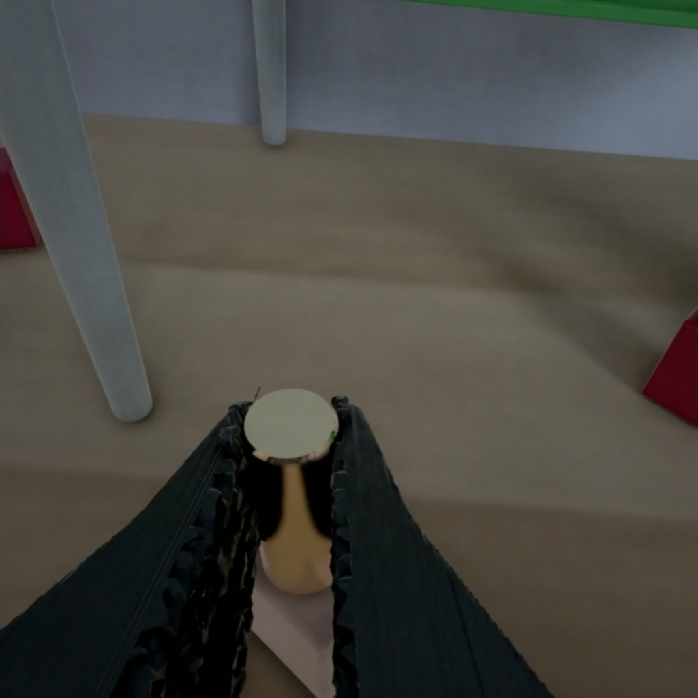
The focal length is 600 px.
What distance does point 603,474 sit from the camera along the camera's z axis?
17.4 cm

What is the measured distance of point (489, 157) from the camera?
311 millimetres

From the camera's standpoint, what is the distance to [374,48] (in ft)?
0.965

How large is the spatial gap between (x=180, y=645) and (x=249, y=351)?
14.8cm

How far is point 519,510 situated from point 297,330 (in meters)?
0.095

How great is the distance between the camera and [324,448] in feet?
0.275

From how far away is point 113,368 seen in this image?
160mm

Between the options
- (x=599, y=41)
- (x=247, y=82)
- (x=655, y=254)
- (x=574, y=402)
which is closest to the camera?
(x=574, y=402)

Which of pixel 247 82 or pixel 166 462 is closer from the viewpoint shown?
pixel 166 462

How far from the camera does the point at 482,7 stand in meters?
0.099

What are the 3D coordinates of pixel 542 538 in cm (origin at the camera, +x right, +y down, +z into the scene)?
(5.2, 5.0, 15.9)

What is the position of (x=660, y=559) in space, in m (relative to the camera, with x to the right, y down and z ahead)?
(0.082, 0.055, 0.156)

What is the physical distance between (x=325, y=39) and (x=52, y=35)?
21.4 centimetres

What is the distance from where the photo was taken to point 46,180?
0.120 m

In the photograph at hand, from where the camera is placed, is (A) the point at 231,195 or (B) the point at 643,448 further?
(A) the point at 231,195

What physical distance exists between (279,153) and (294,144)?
0.012 metres

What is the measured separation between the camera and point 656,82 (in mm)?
296
